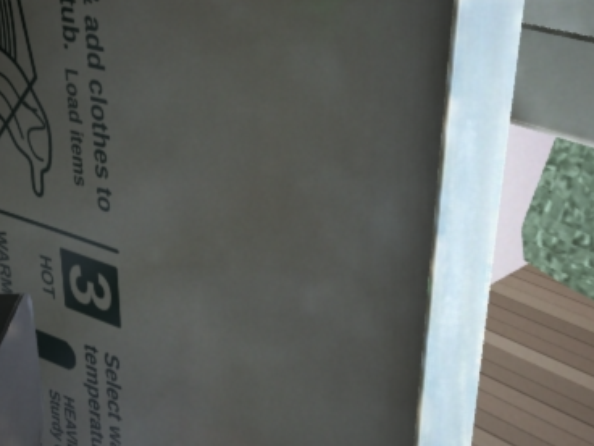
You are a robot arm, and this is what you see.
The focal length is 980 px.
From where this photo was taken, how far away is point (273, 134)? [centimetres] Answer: I'd estimate 19.6 centimetres.
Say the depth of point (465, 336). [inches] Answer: Maybe 6.9 inches.
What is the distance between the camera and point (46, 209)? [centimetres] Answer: That's 24.6 centimetres.
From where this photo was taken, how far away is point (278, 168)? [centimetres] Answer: Estimated at 19.9 centimetres.
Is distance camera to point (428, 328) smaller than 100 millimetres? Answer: Nope.
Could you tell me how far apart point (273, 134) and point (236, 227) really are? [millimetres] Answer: 25 millimetres or so.
